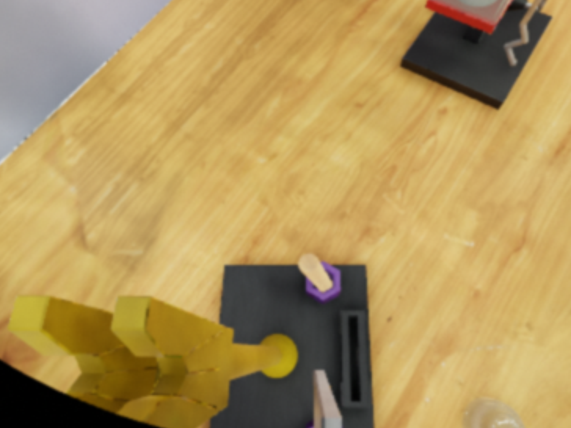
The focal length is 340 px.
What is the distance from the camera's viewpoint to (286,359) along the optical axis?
241mm

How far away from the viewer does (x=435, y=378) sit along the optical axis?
0.815 ft

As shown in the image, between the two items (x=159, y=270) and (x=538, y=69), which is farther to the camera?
(x=538, y=69)

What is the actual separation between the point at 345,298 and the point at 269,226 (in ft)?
0.31

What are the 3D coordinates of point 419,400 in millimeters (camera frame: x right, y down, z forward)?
(103, 143, 244)

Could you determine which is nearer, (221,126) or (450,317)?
(450,317)

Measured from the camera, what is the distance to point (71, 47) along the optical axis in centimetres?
38.7

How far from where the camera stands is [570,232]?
0.28 meters

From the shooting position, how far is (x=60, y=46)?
14.85 inches

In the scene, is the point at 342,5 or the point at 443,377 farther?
the point at 342,5

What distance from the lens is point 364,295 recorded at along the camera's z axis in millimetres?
267

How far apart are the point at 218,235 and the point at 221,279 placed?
0.04 m

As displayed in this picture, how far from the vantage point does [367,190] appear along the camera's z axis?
31.5 centimetres

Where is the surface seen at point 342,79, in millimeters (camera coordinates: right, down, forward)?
(63, -142, 367)

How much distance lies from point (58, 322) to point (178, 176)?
30.1 centimetres

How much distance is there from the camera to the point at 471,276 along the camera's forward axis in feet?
0.90

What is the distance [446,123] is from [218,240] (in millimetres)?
249
